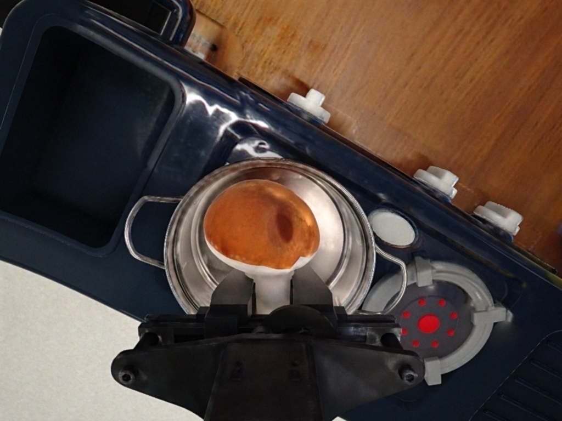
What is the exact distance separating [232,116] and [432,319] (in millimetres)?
168

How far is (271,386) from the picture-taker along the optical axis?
8.5cm

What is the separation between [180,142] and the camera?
0.577ft

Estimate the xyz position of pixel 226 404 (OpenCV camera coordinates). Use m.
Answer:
(-0.013, 0.047, 0.080)

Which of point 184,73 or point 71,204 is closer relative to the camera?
point 184,73

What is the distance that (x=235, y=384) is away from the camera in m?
0.086

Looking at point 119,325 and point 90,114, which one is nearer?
point 90,114

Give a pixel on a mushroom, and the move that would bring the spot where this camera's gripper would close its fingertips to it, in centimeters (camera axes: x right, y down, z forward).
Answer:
[235,226], offset (-1.3, -3.4, -5.0)

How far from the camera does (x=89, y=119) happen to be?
20.3cm

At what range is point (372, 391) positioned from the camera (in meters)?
0.109

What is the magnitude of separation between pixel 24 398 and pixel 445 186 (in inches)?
58.59

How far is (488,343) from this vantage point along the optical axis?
0.209 meters

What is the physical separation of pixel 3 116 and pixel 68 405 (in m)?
1.324

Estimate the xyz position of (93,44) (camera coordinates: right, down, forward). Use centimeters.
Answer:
(-10.9, -9.6, 19.0)

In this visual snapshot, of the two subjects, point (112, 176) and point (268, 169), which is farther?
point (112, 176)

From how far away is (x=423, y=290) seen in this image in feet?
0.651

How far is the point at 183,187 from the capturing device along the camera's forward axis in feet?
0.598

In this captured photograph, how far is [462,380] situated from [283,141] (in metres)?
0.194
